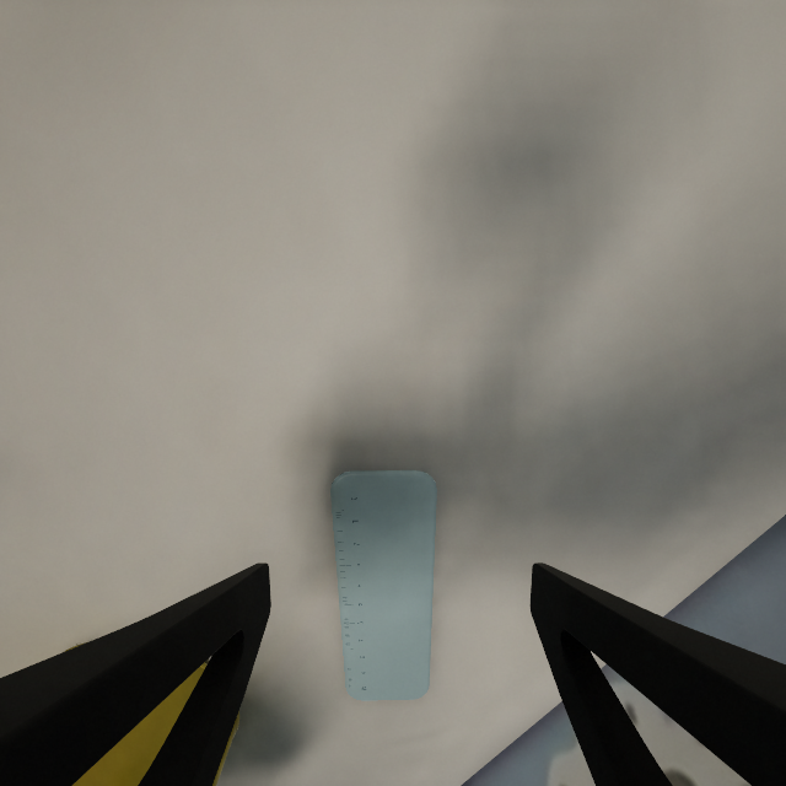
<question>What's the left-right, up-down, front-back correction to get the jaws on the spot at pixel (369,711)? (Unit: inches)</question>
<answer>left: 0.5 in, down: 4.3 in, forward: 2.1 in</answer>
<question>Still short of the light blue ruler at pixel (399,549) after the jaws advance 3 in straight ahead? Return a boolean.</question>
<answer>false</answer>
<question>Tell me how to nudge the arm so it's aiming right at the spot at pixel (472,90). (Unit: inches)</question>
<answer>right: 0.7 in, up: 5.0 in</answer>
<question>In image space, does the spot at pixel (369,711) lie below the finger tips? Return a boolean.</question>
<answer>true</answer>
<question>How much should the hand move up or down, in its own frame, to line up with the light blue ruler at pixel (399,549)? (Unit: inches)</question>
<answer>down: 0.5 in</answer>
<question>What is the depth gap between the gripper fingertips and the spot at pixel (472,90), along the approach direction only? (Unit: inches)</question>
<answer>about 0.5 in</answer>
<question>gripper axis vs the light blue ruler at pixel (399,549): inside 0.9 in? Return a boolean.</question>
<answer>true</answer>
